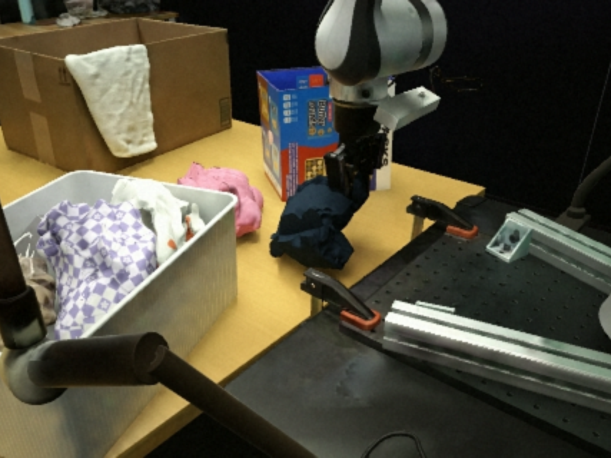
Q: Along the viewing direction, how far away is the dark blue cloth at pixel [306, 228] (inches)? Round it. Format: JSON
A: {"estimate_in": 34}
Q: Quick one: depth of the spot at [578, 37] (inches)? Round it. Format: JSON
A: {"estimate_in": 88}
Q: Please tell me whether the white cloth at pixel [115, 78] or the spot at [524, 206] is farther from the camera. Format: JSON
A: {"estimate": "spot at [524, 206]"}
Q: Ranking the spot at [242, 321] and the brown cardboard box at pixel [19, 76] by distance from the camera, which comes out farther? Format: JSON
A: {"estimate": "brown cardboard box at pixel [19, 76]"}
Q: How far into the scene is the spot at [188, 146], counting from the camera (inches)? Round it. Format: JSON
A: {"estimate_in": 57}
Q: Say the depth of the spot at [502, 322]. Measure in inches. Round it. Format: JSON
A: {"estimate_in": 25}
